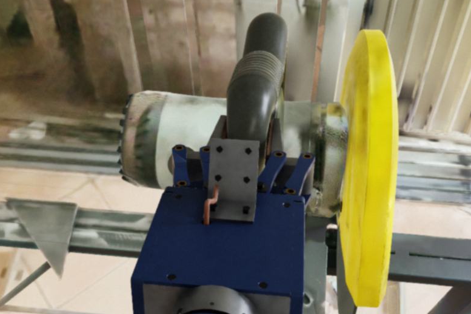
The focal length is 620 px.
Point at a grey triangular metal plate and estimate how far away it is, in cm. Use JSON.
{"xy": [53, 220], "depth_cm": 95.7}
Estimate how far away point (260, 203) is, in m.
0.345
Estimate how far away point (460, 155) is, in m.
1.989
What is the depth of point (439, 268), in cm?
88.2
